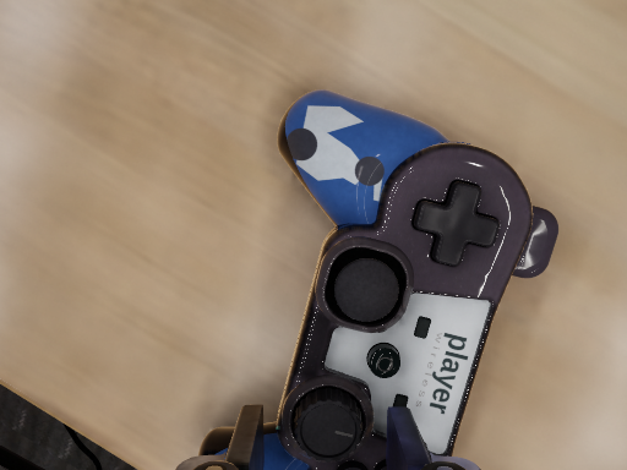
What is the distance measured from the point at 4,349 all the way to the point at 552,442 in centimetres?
21.6

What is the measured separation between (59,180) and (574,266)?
194mm

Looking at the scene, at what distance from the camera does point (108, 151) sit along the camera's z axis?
0.774ft

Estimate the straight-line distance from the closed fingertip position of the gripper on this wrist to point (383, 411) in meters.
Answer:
0.020

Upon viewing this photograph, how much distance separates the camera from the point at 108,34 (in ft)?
0.757

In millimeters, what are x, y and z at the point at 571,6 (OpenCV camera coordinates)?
(89, -79, 216)

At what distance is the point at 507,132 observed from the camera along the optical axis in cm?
22.3

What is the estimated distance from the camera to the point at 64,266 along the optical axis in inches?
9.56

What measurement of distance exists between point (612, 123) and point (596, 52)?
25mm

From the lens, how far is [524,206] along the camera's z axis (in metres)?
0.185

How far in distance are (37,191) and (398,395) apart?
6.10 inches

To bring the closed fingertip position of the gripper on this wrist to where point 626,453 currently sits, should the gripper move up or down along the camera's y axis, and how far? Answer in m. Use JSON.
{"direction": "down", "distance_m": 0.020}

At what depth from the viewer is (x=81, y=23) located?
0.231 meters

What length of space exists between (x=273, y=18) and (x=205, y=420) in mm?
154

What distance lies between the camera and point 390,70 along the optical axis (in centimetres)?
22.4

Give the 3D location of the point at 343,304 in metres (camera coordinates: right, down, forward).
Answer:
(0.009, 0.020, 0.180)

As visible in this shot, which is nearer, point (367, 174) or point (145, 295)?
point (367, 174)

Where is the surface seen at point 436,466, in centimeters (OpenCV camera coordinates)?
(2.9, 5.4, 14.6)

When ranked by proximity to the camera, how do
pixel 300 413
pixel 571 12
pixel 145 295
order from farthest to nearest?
pixel 145 295, pixel 571 12, pixel 300 413

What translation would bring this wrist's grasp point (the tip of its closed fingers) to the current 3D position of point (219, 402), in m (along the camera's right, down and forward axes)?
(-0.040, 0.004, 0.053)

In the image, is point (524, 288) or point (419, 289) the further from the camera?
point (524, 288)

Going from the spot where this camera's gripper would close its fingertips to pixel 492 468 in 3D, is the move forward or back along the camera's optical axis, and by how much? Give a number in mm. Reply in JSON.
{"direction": "forward", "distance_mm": 47}

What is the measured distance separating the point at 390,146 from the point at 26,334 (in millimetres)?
163

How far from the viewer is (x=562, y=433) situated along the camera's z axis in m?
0.234

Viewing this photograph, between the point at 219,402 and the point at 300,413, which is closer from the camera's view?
the point at 300,413

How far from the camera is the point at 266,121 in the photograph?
0.753ft

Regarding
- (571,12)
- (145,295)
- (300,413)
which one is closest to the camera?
(300,413)
